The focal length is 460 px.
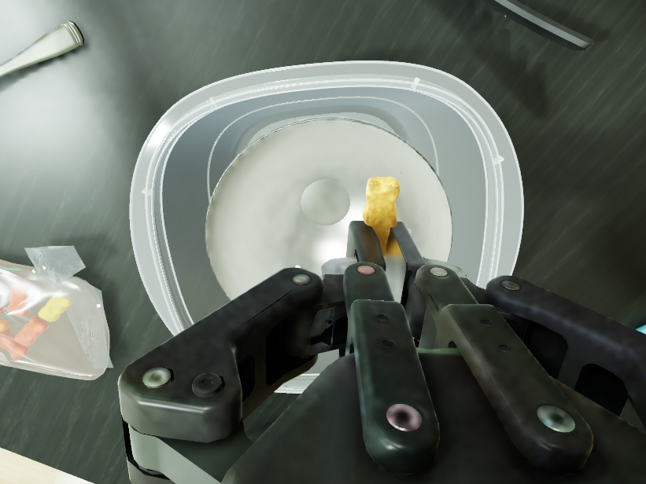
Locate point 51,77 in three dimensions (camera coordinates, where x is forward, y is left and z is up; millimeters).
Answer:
(248, 151, 92)

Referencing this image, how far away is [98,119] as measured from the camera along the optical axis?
0.259 meters

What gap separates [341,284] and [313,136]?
0.431ft

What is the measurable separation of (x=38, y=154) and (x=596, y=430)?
0.298 m

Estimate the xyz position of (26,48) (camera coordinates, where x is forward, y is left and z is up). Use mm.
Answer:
(238, 158, 103)

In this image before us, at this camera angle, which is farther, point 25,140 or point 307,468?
point 25,140

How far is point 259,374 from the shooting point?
0.359 feet

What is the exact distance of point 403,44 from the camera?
0.808 ft

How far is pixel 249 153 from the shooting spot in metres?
0.227

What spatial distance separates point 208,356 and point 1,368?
334 mm

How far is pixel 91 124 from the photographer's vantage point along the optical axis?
260 millimetres

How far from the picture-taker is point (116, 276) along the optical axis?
0.303m

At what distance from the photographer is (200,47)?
0.244 meters

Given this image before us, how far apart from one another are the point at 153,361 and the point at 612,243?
0.307 meters

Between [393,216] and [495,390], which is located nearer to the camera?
[495,390]

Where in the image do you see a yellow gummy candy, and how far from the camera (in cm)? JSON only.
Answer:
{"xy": [384, 208], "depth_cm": 15.9}

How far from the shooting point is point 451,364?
3.82 inches

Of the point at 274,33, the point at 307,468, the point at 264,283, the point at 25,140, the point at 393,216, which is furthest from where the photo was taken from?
the point at 25,140
